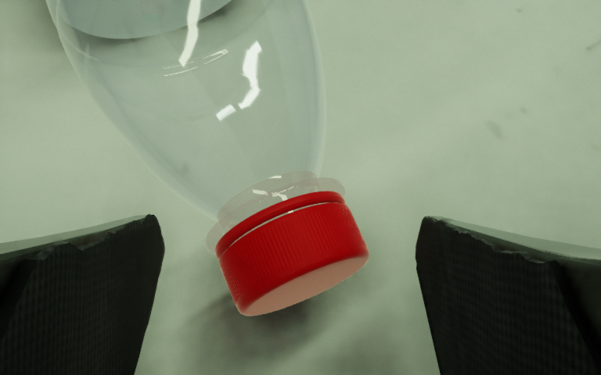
Now find how far pixel (x=195, y=210) is from pixel (x=78, y=201). Report lengths in mm.
Answer: 31 mm.
Which has the lower depth value, pixel (x=195, y=210) or pixel (x=77, y=306)?
Answer: Pixel (x=77, y=306).
What is the depth value of pixel (x=78, y=201) in mm?
Answer: 162 mm.
Measure the straight-line distance from pixel (x=489, y=30) to pixel (x=321, y=193). Report lengths in mm.
Answer: 128 mm.
Report the depth difference of pixel (x=489, y=30) with respect to pixel (x=321, y=193). Report lengths in mm.
Answer: 93 mm.
